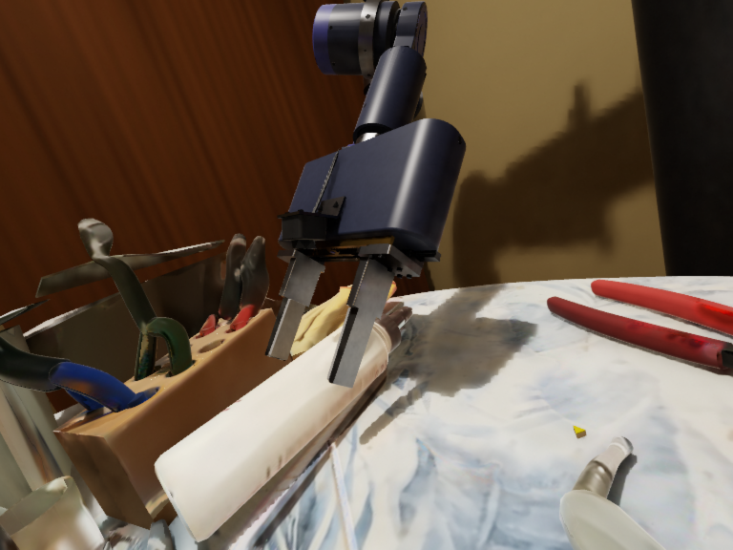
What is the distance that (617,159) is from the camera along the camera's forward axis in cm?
88.9

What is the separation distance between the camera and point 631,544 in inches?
4.22

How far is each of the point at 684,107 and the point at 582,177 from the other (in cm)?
61.4

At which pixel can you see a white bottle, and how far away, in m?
(257, 439), 0.184 m

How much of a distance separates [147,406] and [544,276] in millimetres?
1232

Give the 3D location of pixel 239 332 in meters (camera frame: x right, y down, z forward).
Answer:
(-0.116, 0.051, 0.275)

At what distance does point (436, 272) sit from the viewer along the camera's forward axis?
1.59 meters

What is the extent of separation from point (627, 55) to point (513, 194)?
0.42 metres

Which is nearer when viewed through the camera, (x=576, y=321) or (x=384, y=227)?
(x=384, y=227)

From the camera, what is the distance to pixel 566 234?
1.06 meters

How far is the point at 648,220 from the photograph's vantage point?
0.89 m

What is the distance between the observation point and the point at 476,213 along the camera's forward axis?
127.8 cm

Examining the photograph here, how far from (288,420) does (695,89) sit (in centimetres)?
53.8

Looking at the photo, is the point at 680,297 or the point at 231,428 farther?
the point at 680,297

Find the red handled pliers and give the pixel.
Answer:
[686, 343]

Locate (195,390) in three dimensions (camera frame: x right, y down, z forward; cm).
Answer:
(-12.8, 8.5, 22.4)

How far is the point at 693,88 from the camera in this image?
0.39 meters

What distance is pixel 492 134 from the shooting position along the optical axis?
1.10 metres

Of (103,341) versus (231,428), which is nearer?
(231,428)

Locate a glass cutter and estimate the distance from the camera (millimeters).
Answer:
[596,511], 120 millimeters
